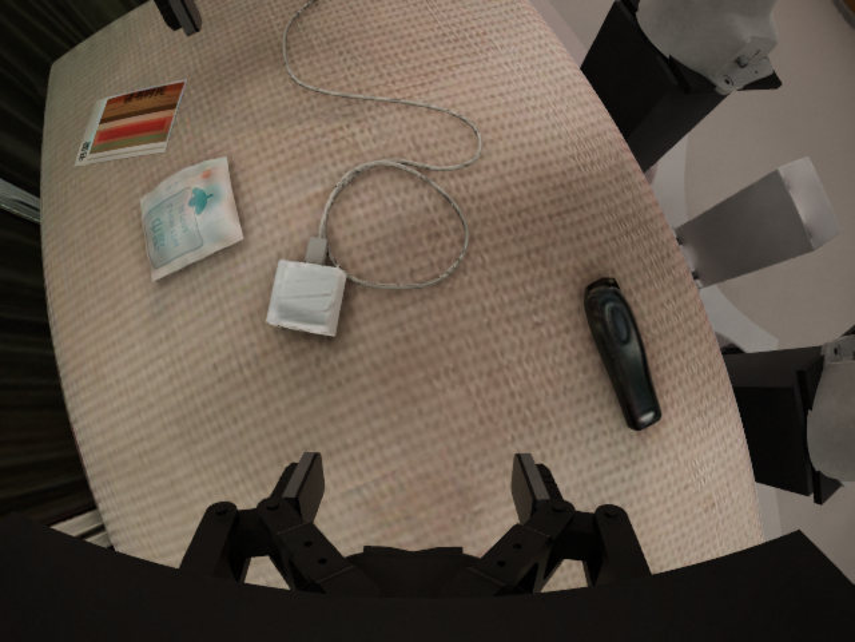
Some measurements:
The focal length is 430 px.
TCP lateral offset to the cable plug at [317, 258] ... left 3.2 in
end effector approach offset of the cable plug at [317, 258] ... 6.2 in
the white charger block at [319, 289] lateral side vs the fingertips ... left
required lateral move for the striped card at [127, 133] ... left
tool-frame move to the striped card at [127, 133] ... left 12.6 in, up 8.8 in, forward 8.6 in
